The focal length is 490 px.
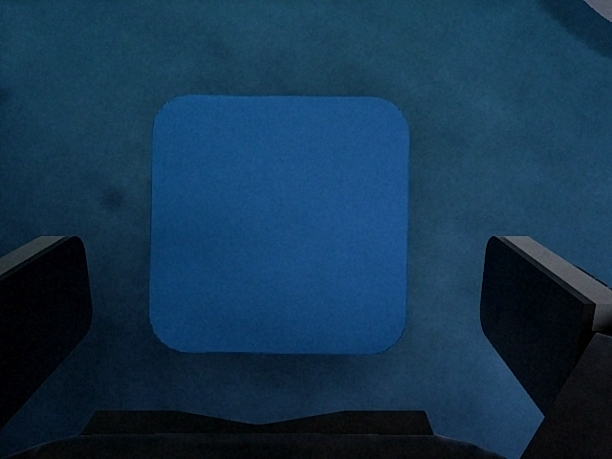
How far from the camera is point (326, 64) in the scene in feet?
0.56

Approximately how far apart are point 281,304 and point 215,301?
0.61 inches

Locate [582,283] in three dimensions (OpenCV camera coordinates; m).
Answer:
(0.042, 0.008, 0.075)

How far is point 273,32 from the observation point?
0.562 ft

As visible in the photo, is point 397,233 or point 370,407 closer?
point 397,233

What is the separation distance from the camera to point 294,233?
11.7cm

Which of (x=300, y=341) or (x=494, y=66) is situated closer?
(x=300, y=341)

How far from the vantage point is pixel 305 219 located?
0.12 metres

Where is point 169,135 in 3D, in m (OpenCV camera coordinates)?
(-0.032, -0.022, 0.117)

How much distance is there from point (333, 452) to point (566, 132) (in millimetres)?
166

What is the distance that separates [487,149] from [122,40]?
5.19 inches

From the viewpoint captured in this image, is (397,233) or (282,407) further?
(282,407)

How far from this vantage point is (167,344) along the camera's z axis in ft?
0.38

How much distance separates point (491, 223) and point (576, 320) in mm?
106

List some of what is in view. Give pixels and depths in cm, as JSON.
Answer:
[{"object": "blue block", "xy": [304, 255], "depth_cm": 11.7}]

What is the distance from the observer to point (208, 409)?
0.17 m

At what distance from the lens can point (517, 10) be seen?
0.561 feet

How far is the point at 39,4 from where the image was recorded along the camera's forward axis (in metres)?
0.17
